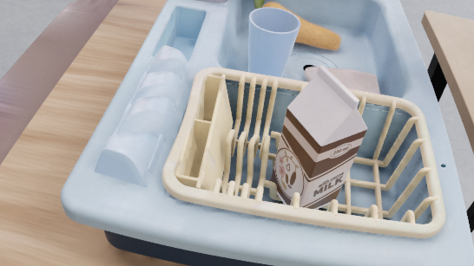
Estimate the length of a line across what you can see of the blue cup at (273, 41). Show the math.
Physical span ≈ 4.1 cm
Edges: (249, 37), (293, 45)
Span in pixels = √((293 - 249)² + (45 - 37)²) = 45 px
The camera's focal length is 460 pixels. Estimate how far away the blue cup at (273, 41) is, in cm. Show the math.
Depth = focal length × physical span / span in pixels = 460 × 4.1 / 45 = 41.9 cm
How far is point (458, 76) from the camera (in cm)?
58.1
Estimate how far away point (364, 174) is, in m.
0.357
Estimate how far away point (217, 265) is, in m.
0.304
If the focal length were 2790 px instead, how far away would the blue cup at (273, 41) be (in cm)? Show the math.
Depth = focal length × physical span / span in pixels = 2790 × 4.1 / 45 = 254.2 cm
